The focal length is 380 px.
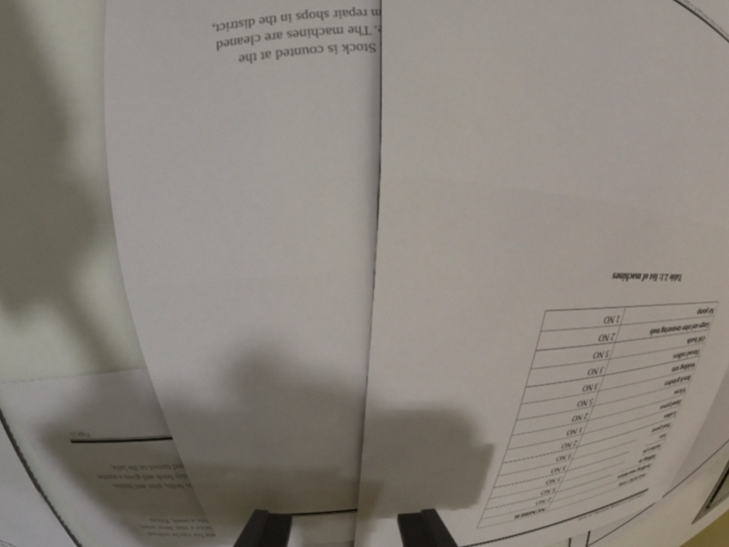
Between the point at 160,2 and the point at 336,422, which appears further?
the point at 336,422

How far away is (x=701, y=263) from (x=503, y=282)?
10.2cm

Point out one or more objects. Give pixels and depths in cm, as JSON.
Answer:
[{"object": "white sheet", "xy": [521, 323], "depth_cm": 11.1}]

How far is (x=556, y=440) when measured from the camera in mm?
130

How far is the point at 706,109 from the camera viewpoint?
0.325 feet

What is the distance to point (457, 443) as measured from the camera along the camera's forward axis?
0.400ft

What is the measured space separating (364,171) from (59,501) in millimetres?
204

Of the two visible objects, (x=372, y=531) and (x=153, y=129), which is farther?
(x=372, y=531)

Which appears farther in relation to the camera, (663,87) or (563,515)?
(563,515)

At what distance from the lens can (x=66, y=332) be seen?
0.100 meters

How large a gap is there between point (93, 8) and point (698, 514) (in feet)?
1.751

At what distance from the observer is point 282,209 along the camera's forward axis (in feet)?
0.314

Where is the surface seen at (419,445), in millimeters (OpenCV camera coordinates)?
(19, 58, 120)

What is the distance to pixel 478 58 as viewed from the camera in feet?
0.292

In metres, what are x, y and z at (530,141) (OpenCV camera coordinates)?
(0.047, -0.036, 0.095)

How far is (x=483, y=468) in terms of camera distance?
0.128 m

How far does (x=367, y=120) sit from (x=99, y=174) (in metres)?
0.080

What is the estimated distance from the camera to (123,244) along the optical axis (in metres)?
0.092
